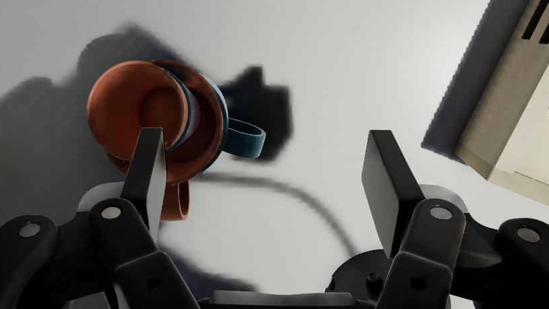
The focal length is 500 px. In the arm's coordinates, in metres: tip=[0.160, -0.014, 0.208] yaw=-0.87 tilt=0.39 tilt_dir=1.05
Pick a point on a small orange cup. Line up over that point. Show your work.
Small orange cup: pixel (109, 104)
Spot straight below the gripper: (278, 96)
Gap right in the image ≈ -0.071 m
Gap up in the image ≈ 0.005 m
Image right, in the arm's axes = (cos(yaw), sin(yaw)) = (cos(-0.87), sin(-0.87)) = (0.645, -0.764)
Image up, in the arm's axes = (-sin(yaw), cos(yaw)) = (0.764, 0.645)
Move = gap right * image right + gap up * image up = -0.071 * (0.645, -0.764) + 0.005 * (0.764, 0.645) = (-0.042, 0.057) m
New position = tip + move = (0.160, -0.014) + (-0.042, 0.057) = (0.118, 0.043) m
Length of the move = sqrt((-0.042)^2 + 0.057^2) = 0.071 m
Already lined up (within 0.02 m)? 0.071 >= 0.02, so no
